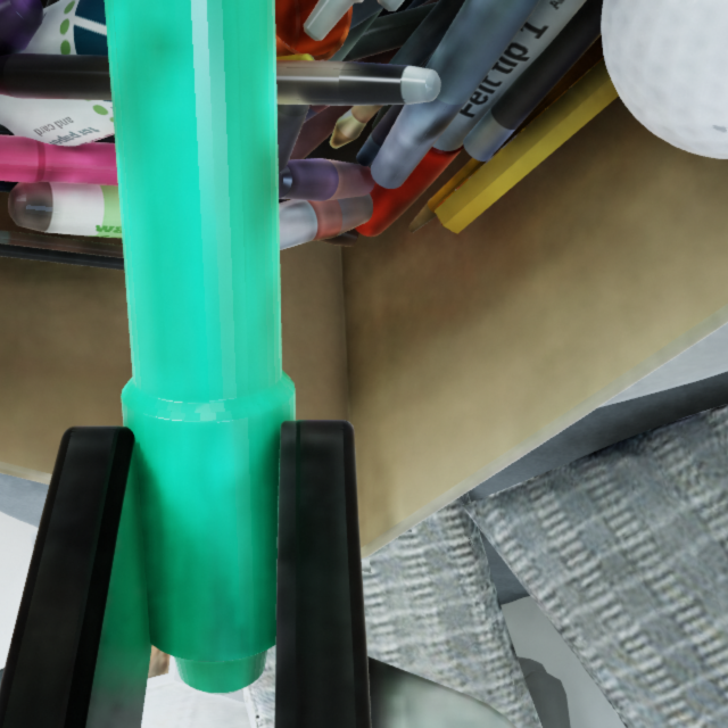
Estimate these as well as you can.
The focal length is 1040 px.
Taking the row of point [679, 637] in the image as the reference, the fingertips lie above it.
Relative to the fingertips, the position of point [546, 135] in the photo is higher.
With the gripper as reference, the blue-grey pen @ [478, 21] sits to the right.
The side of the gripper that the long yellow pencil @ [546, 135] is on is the right.
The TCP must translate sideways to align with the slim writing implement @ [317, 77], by 0.4 inches right.
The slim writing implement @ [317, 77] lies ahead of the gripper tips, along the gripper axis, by 3.1 inches.
